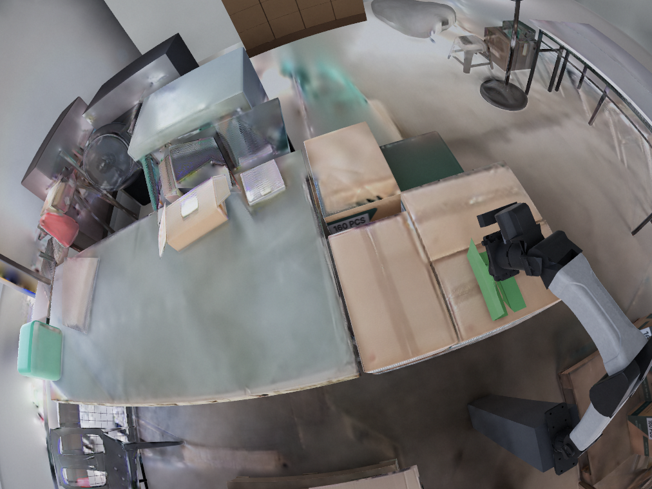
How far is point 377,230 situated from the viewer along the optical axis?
91.6cm

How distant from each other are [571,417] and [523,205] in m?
0.595

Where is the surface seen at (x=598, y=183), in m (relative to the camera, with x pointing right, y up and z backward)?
(2.060, 0.457, -1.463)

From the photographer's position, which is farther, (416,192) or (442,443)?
(442,443)

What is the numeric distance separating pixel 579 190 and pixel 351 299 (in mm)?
1946

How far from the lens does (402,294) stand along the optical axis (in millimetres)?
807

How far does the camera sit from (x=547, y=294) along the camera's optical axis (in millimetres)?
680

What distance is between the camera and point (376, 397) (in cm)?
134.7

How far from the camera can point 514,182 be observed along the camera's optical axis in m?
0.855

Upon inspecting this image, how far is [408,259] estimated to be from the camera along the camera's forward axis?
2.787 ft

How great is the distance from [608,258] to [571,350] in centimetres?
69.5

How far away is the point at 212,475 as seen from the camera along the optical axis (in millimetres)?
1301

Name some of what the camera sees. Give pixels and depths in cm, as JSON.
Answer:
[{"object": "green folder", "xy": [478, 265], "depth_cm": 69.3}, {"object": "mint green container", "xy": [36, 343], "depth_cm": 88.3}, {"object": "dark grey chair", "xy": [127, 452], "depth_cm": 106.8}, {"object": "brown carton", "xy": [390, 319], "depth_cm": 78.5}, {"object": "small carton", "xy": [199, 214], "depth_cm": 104.5}]

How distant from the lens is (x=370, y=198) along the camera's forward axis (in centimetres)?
98.6

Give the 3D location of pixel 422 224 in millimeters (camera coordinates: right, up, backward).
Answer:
(304, 63, -878)

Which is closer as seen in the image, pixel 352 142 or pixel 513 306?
pixel 513 306

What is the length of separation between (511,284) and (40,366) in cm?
205.6
